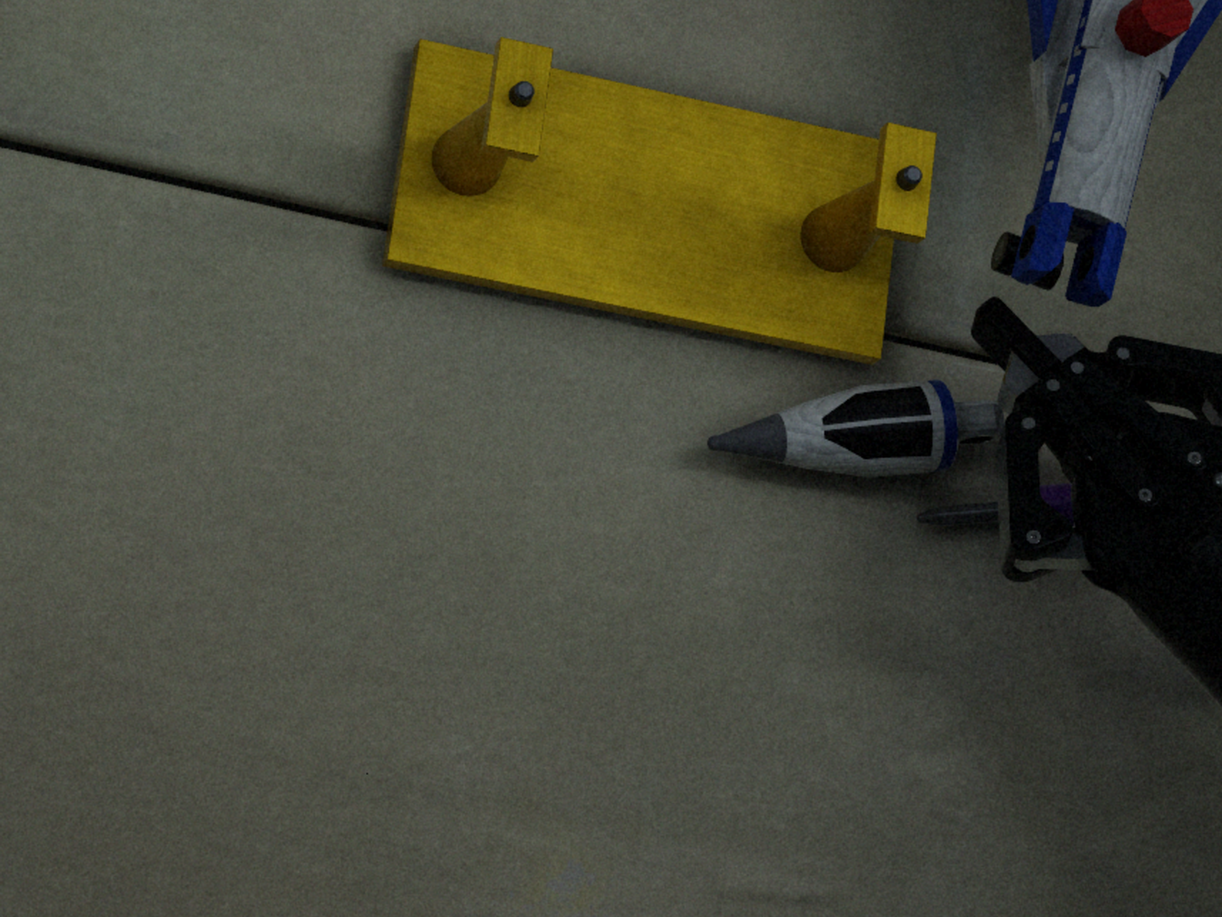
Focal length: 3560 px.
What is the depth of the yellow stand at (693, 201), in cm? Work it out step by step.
True span ≈ 20.1 cm
Endpoints: (400, 143), (893, 242)
Span in the image = √((893 - 400)² + (242 - 143)²) = 503 px
Distance = focal length · true span / span in the image = 3560 · 20.1 / 503 = 142.3 cm
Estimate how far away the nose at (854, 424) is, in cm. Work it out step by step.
True span ≈ 3.4 cm
Endpoints: (852, 387), (859, 476)
Span in the image = √((859 - 852)² + (476 - 387)²) = 89 px
Distance = focal length · true span / span in the image = 3560 · 3.4 / 89 = 136.0 cm
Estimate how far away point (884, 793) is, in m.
1.378
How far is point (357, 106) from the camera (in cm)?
137.3
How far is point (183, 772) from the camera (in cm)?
129.8
